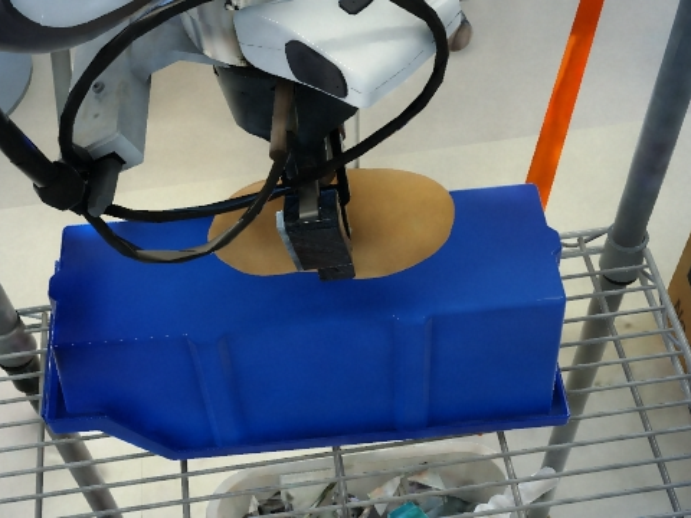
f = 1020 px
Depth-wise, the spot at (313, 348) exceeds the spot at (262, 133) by 15.3 centimeters.
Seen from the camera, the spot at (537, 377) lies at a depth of 69.6 centimeters.
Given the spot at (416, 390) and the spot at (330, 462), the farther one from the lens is the spot at (330, 462).
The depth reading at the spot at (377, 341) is 64.8 centimeters.
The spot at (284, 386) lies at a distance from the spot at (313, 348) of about 4.6 centimeters.
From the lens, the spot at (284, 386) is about 67.8 centimeters away.
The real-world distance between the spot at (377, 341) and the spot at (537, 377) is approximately 12.2 centimeters.
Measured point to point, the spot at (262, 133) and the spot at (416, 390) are 25.7 centimeters apart.
